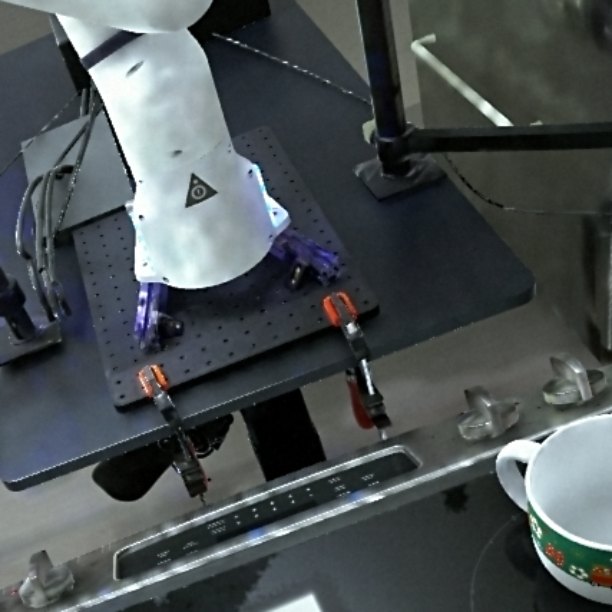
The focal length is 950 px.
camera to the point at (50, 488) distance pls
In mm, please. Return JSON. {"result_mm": 2216}
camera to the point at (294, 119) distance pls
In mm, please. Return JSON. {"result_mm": 1417}
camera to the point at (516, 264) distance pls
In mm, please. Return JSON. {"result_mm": 1068}
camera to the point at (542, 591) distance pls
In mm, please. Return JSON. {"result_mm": 710}
